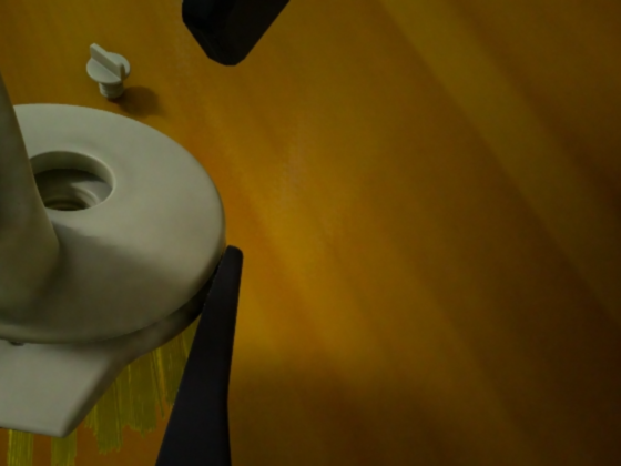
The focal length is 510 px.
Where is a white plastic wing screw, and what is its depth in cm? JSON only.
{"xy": [109, 82], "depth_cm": 23.8}
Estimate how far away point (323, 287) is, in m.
0.23
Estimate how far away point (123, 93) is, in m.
0.26
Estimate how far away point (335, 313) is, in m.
0.22
